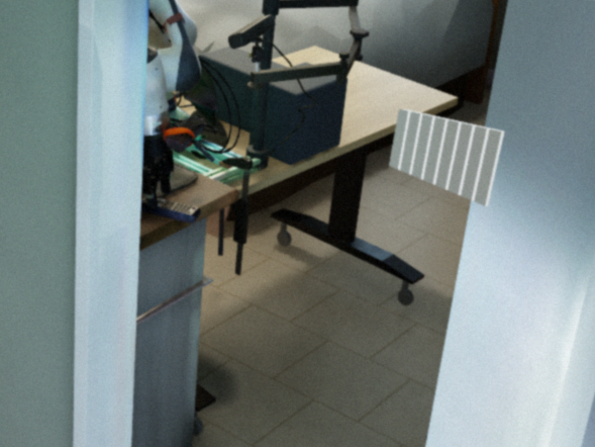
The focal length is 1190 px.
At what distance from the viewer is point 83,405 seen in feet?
7.993

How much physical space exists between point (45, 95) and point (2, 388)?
0.750m

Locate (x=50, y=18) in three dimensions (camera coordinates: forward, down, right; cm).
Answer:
(215.2, -37.0, -44.8)

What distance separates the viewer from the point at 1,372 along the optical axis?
2.611 meters

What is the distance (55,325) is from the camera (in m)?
2.437

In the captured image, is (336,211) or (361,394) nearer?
(361,394)

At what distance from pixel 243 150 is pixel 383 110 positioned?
1.910 feet

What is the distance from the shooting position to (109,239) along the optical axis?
2.307 m

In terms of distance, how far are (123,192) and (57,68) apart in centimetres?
27.3

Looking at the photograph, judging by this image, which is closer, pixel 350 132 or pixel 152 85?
pixel 152 85

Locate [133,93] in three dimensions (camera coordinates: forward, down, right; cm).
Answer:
(221.8, -24.2, -30.5)

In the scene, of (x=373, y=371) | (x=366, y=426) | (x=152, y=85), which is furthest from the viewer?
(x=373, y=371)

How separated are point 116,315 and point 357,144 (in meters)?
1.324

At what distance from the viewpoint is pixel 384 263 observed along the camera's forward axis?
4161 mm

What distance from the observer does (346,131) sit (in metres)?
3.583

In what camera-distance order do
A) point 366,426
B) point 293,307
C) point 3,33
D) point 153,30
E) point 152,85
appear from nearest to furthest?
point 3,33
point 152,85
point 153,30
point 366,426
point 293,307

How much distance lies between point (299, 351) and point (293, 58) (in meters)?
1.014

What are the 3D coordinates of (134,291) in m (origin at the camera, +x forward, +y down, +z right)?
(2.433, 0.140, -0.333)

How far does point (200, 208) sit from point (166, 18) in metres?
0.440

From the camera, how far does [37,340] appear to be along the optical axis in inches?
98.05

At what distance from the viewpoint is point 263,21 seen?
8.632ft

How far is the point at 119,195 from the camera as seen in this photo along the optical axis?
2.287 m

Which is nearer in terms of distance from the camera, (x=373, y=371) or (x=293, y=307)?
(x=373, y=371)
